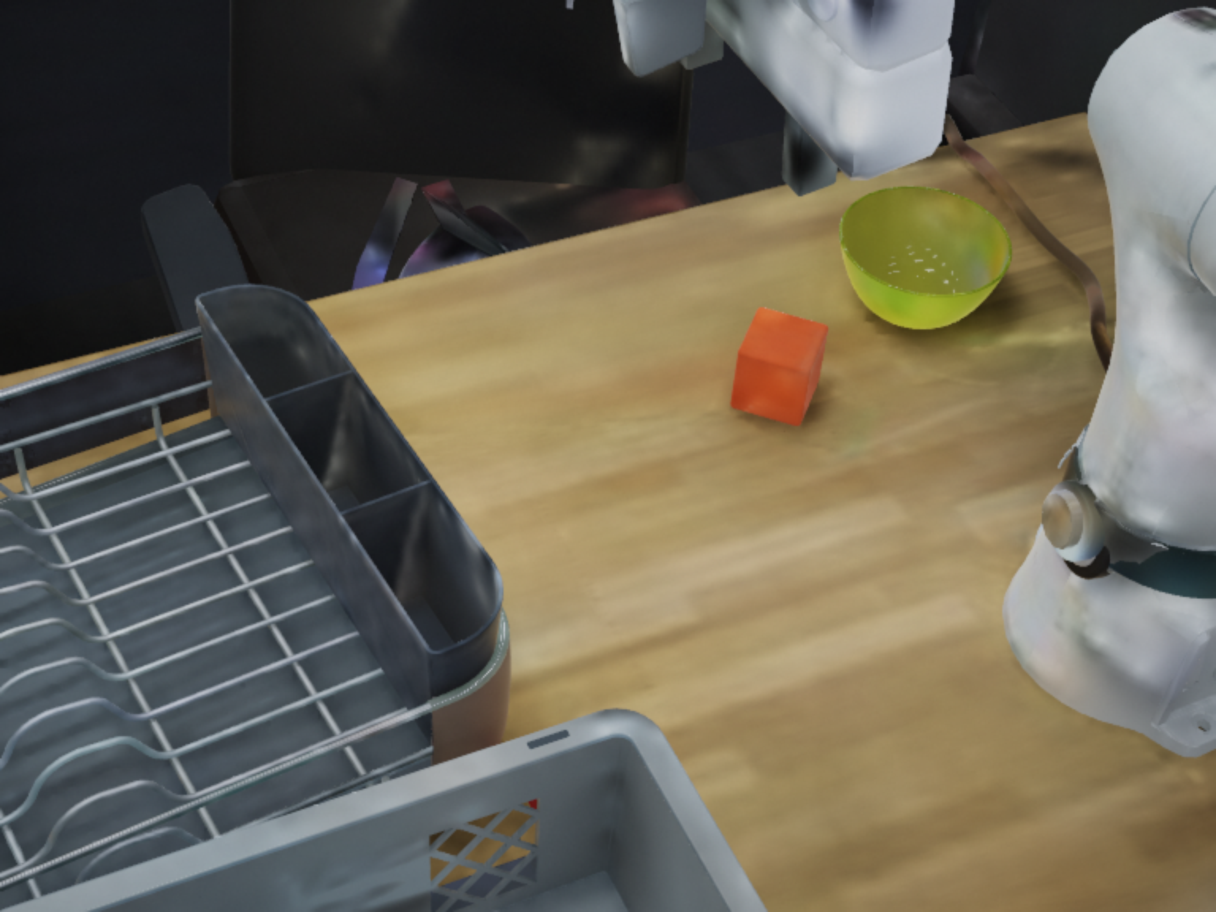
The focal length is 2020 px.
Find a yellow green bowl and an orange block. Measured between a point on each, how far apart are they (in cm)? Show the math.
Yellow green bowl: pixel (939, 244), depth ≈ 146.3 cm
Orange block: pixel (787, 363), depth ≈ 131.4 cm
Gap in the image plane ≈ 15.4 cm
Depth gap = 146.3 − 131.4 = 14.9 cm
Distance = √(gap in the image plane² + depth gap²) = √(15.4² + 14.9²) = 21.4 cm
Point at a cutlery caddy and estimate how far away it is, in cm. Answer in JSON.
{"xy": [307, 396], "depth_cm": 113.0}
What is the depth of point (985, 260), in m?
1.437
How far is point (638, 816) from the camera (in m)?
1.027
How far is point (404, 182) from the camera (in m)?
1.679
